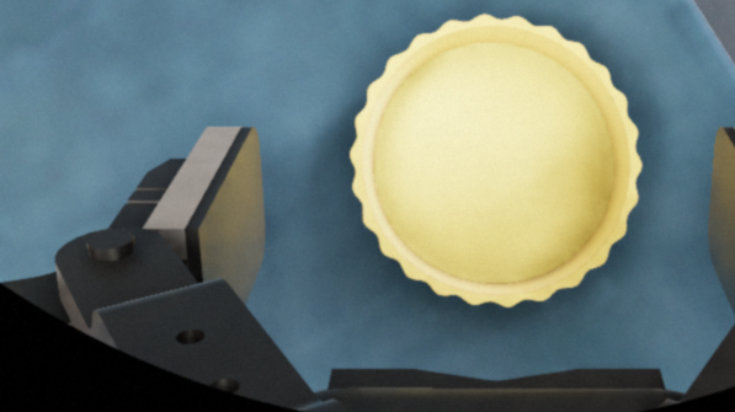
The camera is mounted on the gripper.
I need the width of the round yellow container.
about 4.7 cm
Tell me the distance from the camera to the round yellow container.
about 19.4 cm
